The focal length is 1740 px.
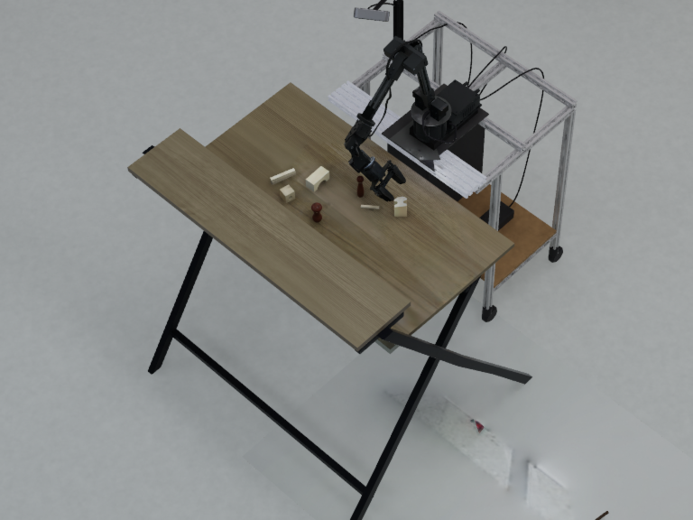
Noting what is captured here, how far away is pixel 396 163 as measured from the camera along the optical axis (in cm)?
451.9

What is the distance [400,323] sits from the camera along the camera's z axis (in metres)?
4.212

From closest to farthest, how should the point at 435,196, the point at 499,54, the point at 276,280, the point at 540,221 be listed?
the point at 276,280, the point at 435,196, the point at 499,54, the point at 540,221

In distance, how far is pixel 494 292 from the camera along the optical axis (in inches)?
196.00

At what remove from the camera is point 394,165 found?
14.295 ft

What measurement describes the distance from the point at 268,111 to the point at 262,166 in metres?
0.193

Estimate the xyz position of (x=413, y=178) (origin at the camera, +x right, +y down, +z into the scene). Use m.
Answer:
(0.174, -0.211, 4.489)

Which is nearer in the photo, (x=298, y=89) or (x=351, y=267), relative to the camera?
(x=351, y=267)

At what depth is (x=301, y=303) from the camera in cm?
408.9

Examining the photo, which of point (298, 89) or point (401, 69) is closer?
point (401, 69)

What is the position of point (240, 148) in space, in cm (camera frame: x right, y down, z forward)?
(-27.8, -29.3, 456.2)

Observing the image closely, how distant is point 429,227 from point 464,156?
0.658 meters

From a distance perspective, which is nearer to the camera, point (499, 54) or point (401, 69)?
point (401, 69)

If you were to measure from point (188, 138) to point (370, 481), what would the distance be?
1.021 m

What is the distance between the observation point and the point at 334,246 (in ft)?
13.746

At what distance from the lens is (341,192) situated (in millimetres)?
4464

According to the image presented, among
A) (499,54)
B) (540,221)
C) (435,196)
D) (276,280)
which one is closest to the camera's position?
(276,280)

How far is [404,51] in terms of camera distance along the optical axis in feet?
14.002

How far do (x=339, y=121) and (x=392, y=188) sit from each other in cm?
26.9

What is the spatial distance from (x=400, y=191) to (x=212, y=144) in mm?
519

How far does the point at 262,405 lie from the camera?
4787mm

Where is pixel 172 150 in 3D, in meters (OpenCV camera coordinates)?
(-0.439, -0.277, 4.387)

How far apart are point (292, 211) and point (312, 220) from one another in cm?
5.9
